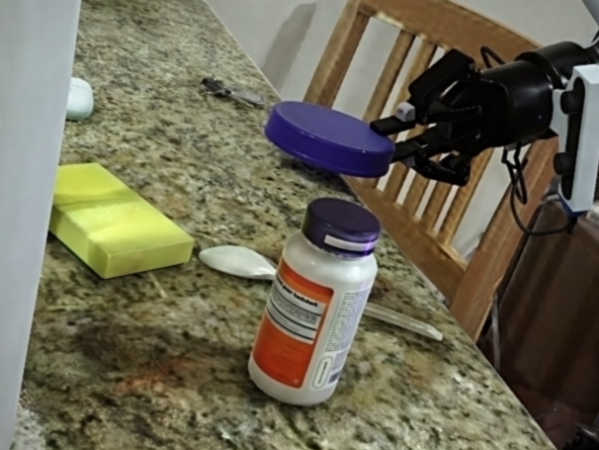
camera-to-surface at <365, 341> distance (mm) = 580
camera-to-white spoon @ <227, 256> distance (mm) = 606
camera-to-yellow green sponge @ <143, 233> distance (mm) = 579
